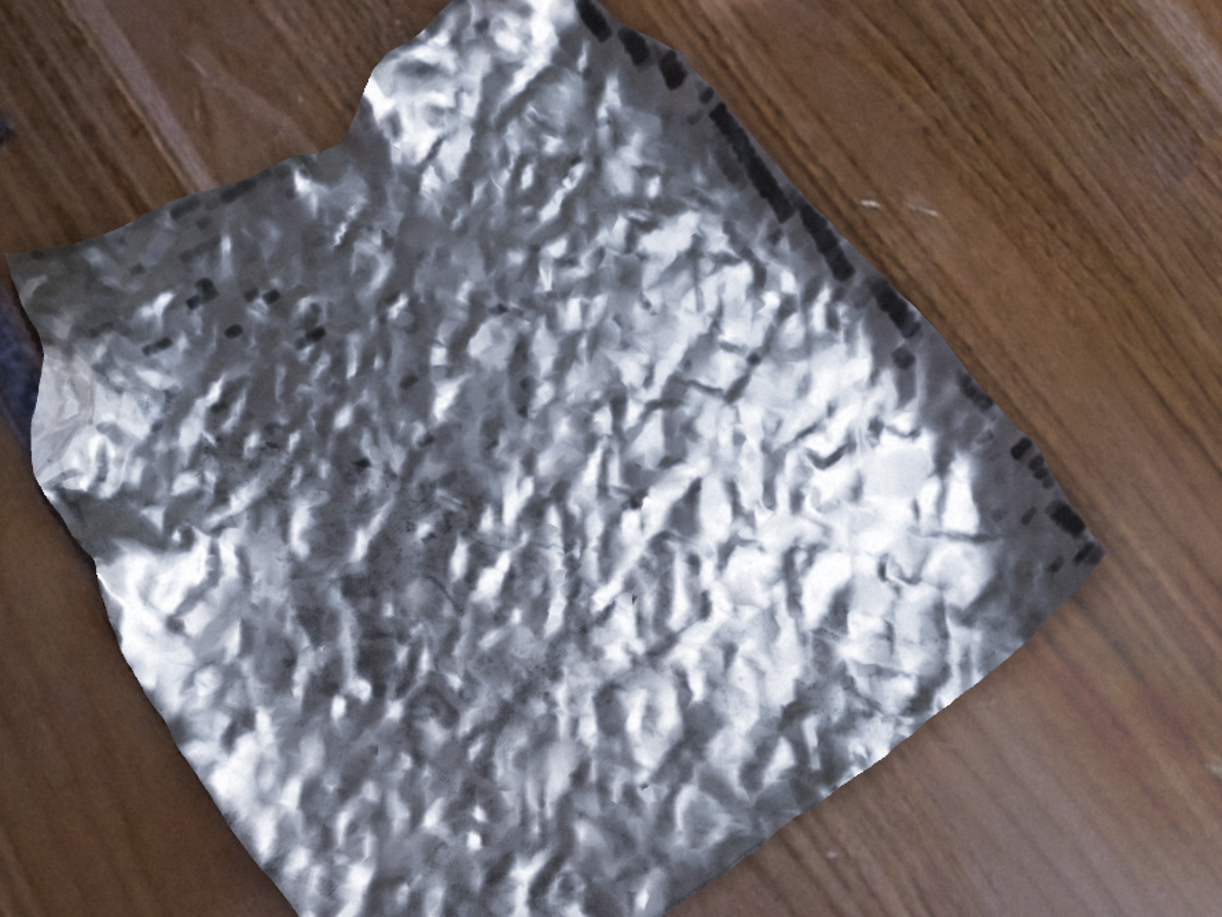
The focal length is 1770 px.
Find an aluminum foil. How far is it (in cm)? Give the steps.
Pixel: (676, 514)
Edge pixels: (158, 712), (834, 226)
Size in the image = sqrt((834 - 158)^2 + (712 - 226)^2) = 833 px
Actual size: about 24.3 cm
Distance = focal length * actual size / size in the image = 1770 * 24.3 / 833 = 51.6 cm
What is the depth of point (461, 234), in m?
0.539
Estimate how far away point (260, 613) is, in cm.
51.3
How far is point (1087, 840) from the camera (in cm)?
48.9
